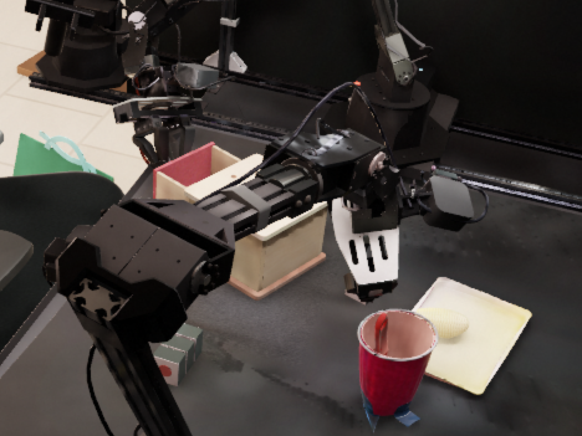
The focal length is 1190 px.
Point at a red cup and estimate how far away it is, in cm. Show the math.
Location: (388, 396)
Opposite edges: (396, 309), (402, 423)
Apparent size = sqrt((402 - 396)**2 + (423 - 309)**2) = 114 px
True size ~ 13.9 cm
Depth = focal length * true size / apparent size = 1190 * 13.9 / 114 = 145.1 cm
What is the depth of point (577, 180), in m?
1.963
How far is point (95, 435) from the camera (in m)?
1.360
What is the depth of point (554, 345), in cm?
159.7
